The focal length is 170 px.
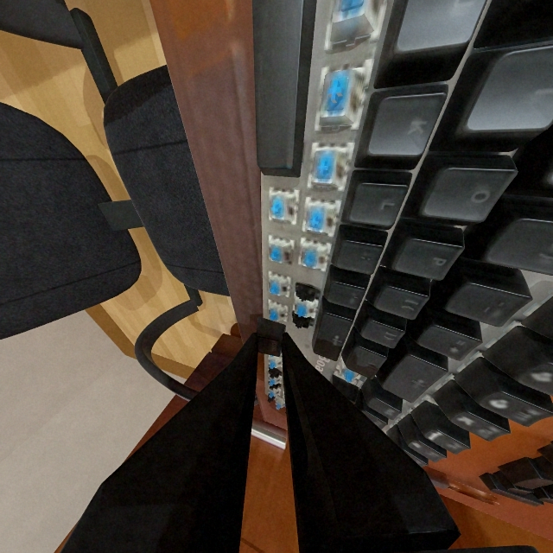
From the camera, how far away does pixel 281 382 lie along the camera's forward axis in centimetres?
18.0

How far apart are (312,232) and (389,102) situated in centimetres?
4.8

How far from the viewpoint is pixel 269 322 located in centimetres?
10.2

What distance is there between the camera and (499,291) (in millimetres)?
49

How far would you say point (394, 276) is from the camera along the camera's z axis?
0.068 m

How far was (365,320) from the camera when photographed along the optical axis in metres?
0.080

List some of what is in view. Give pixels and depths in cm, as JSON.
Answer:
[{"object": "black space bar keycap", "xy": [294, 42], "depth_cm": 4.7}, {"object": "black modifier keycap", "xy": [275, 329], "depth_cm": 9.9}]

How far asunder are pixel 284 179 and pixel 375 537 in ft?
0.328

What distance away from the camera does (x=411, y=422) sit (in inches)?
4.06

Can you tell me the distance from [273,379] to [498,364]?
15.8 centimetres

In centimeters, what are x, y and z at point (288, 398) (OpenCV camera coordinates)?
(0.6, 5.8, 8.1)

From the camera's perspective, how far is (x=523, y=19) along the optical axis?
0.110 ft

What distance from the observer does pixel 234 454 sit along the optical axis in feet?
0.222

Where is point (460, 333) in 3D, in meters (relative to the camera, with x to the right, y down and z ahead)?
(0.065, 0.020, 0.060)

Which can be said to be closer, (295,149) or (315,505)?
(315,505)

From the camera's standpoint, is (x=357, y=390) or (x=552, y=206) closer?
(x=552, y=206)

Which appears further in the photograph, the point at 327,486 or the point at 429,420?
the point at 429,420

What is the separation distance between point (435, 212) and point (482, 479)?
32.6 cm
